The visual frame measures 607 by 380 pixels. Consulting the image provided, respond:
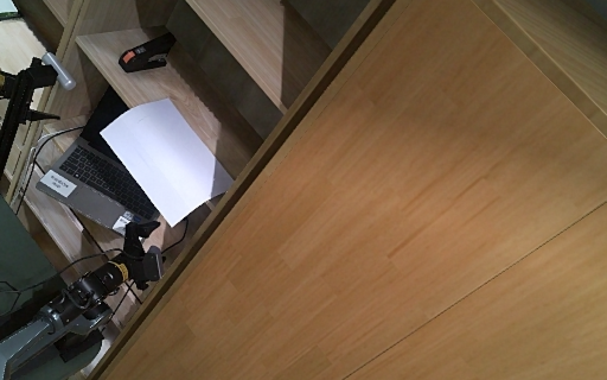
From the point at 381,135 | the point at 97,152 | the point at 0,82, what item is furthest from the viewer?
the point at 97,152

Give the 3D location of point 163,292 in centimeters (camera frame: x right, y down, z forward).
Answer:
(-39.7, 29.0, 165.9)

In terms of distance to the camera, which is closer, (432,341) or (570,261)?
(570,261)

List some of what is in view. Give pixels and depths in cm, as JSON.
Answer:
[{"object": "black stapler", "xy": [157, 50], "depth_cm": 149.8}, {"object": "white paper", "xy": [151, 139], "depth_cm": 139.7}]

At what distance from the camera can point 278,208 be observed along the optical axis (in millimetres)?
1113

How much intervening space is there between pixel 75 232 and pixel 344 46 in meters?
1.122

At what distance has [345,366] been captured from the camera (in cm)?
114.0

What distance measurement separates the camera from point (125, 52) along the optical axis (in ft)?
4.816

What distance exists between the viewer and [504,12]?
771 mm

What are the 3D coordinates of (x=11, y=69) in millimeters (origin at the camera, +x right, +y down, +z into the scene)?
(-866, -357, 1739)

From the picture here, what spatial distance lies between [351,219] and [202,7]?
21.66 inches

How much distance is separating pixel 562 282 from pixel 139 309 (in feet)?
4.006

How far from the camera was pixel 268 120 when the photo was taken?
1.757m

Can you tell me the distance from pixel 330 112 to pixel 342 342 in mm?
448

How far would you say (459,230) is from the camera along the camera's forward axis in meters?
0.907

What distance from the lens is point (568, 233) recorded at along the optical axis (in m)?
0.811

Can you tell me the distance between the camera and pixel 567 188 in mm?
793

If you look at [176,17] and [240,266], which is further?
[176,17]
